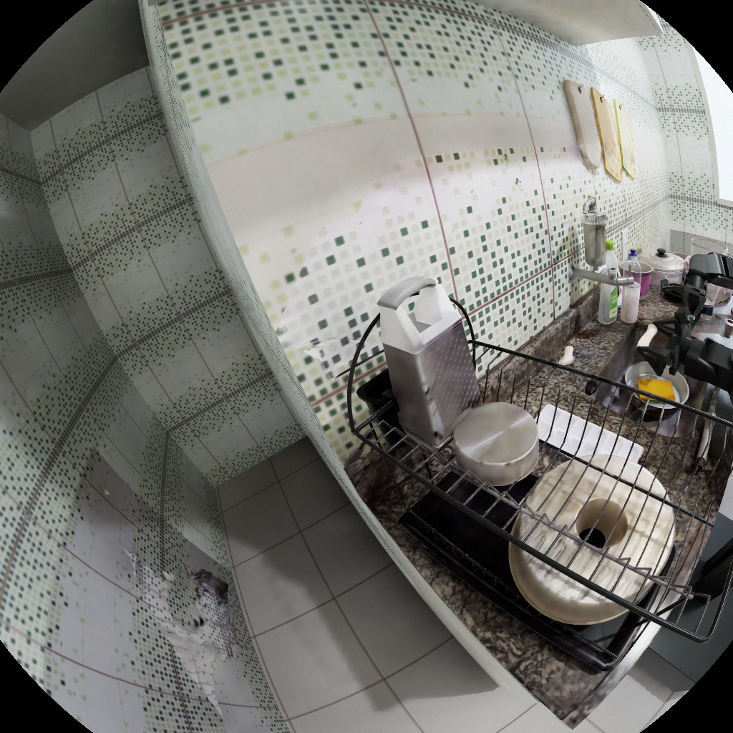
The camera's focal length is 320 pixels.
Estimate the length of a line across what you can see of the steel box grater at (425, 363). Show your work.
Physical size ≈ 8.8 cm
Opposite edges: (388, 372), (470, 353)
Size in pixels = √((470 − 388)² + (372 − 353)²) = 84 px
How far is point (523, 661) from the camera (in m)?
0.231
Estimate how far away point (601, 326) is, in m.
0.722
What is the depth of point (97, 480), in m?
0.773
